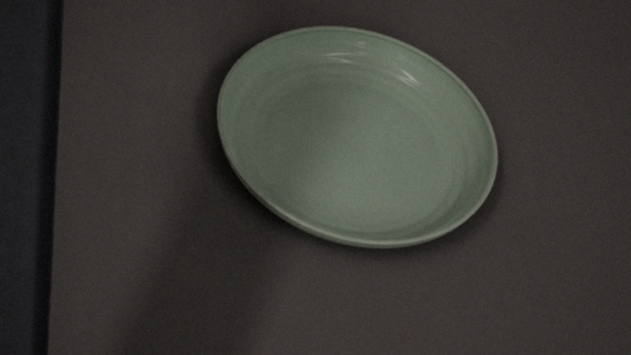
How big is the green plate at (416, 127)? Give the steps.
Real size ≈ 20.0 cm
Opposite edges: (219, 92), (492, 183)
Size in pixels = √((492 − 219)² + (183 − 92)²) = 288 px
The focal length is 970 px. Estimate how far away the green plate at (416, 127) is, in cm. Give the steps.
Depth = focal length × real size / size in pixels = 970 × 20.0 / 288 = 67.4 cm
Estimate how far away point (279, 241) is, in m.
0.635
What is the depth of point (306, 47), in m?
0.728
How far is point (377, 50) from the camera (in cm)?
73.9
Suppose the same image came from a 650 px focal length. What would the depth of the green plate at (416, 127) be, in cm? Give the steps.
Depth = focal length × real size / size in pixels = 650 × 20.0 / 288 = 45.1 cm
